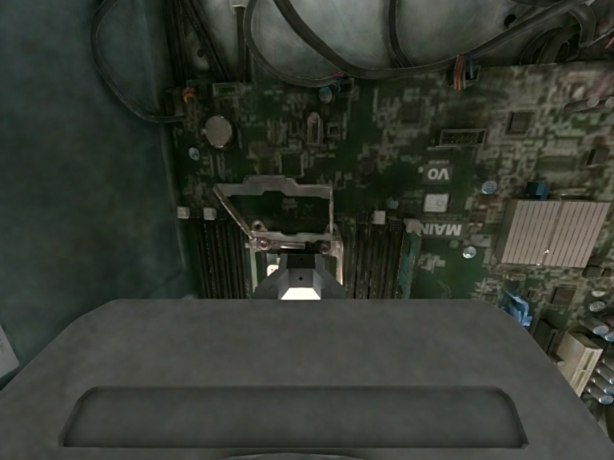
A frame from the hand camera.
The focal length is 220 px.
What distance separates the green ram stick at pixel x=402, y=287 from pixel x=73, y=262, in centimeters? Just about 18.0 centimeters.
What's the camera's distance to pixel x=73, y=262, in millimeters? The depth is 104 millimeters.
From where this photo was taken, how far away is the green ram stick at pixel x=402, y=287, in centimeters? 14.2 centimeters.
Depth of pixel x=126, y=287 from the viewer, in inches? I'd estimate 5.1 inches.
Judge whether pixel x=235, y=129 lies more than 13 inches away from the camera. no
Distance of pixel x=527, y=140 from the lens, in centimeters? Somewhere near 12.4 centimeters.
